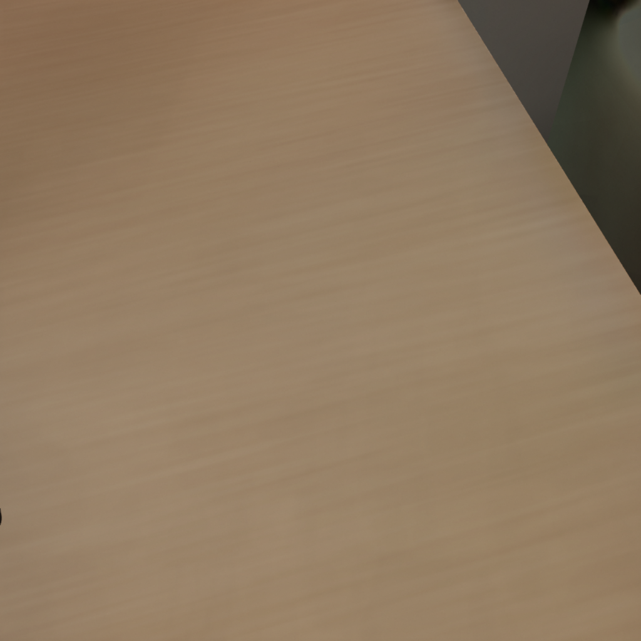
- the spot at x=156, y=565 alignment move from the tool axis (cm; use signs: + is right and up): (-8.9, -17.8)
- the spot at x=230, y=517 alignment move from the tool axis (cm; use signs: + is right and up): (-5.5, -16.2)
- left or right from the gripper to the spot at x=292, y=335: left
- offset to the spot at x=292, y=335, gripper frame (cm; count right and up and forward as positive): (-2.8, -9.2, 30.4)
